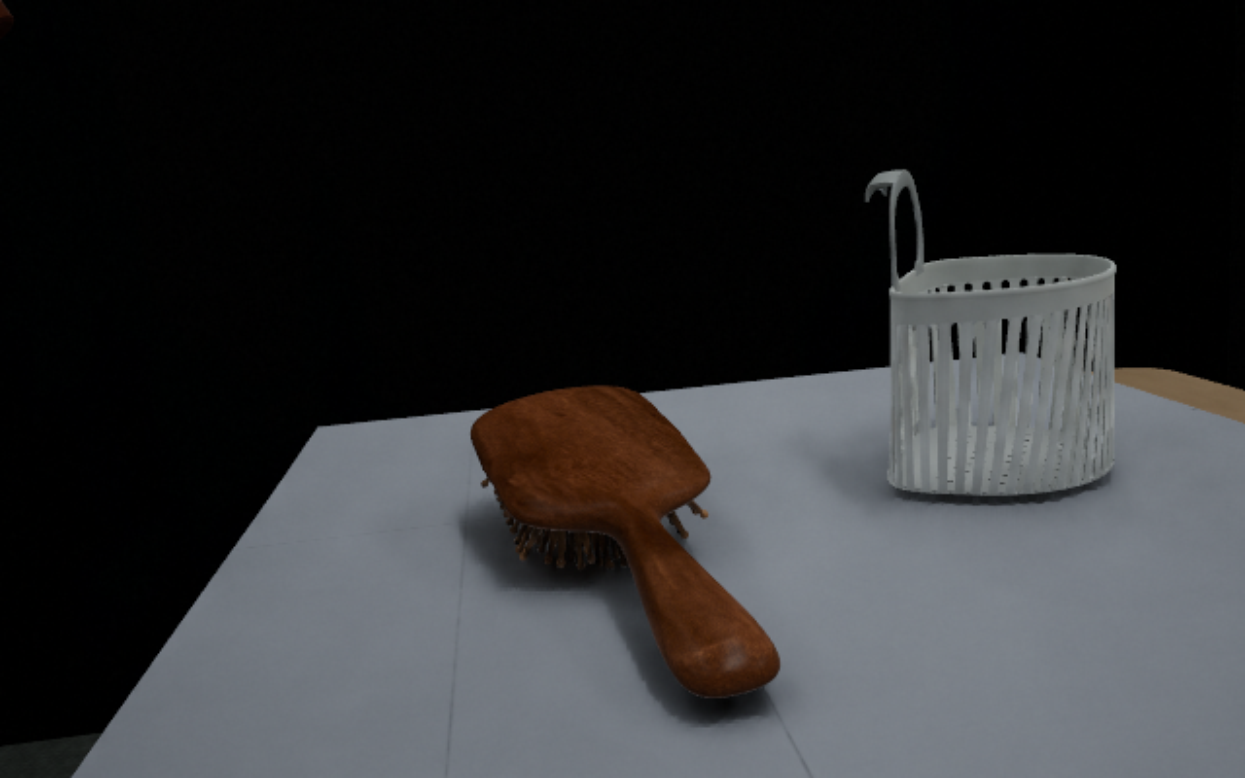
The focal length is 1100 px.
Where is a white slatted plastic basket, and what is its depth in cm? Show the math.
Position in the image: (1051, 461)
Opposite edges: (891, 337), (1114, 320)
Size in pixels = √((1114 - 891)² + (337 - 320)²) = 224 px
Physical size ≈ 9.5 cm
Depth = focal length · physical size / size in pixels = 1100 · 9.5 / 224 = 46.7 cm
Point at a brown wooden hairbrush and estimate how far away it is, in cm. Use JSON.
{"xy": [633, 461], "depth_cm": 42.6}
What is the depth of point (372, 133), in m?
1.538
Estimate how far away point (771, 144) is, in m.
1.618
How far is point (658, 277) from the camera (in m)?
1.654
